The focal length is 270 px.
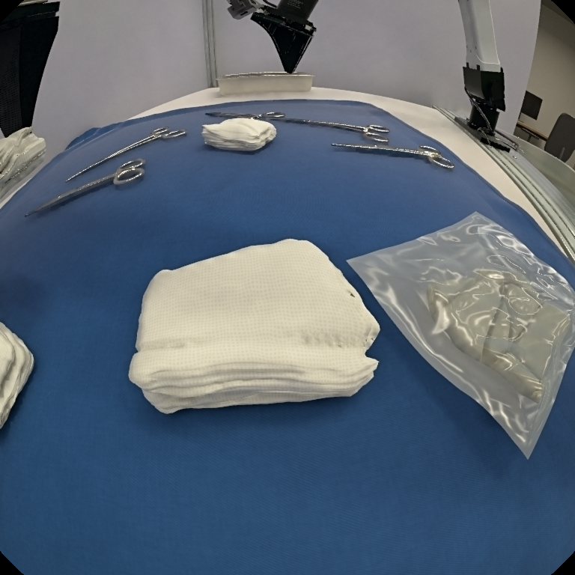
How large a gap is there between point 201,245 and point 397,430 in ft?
0.403

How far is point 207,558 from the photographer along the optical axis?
0.047m

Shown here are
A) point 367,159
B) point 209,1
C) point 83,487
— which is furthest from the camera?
point 209,1

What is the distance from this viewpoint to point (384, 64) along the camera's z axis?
57.1 cm

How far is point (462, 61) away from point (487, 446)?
94.8 centimetres

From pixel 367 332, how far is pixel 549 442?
0.102 m

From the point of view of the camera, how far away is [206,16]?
520mm

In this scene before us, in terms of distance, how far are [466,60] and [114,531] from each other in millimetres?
717

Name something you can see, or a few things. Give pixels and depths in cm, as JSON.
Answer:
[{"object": "silver long clamp", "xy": [156, 134], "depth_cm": 28.4}, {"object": "clear bag", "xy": [486, 312], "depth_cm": 9.0}, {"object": "tray", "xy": [284, 85], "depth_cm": 50.9}]

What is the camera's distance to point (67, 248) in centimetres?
13.9

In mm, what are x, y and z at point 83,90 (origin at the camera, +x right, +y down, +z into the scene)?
(-406, -391, 321)

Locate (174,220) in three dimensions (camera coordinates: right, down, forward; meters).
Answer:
(-0.070, -0.041, 0.152)

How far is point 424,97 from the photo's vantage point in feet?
2.003

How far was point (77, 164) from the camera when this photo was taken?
26.0 cm

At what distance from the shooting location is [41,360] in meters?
0.086

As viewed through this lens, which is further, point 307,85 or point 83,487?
point 307,85

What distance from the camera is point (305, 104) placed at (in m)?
0.400

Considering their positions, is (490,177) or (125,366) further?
(490,177)
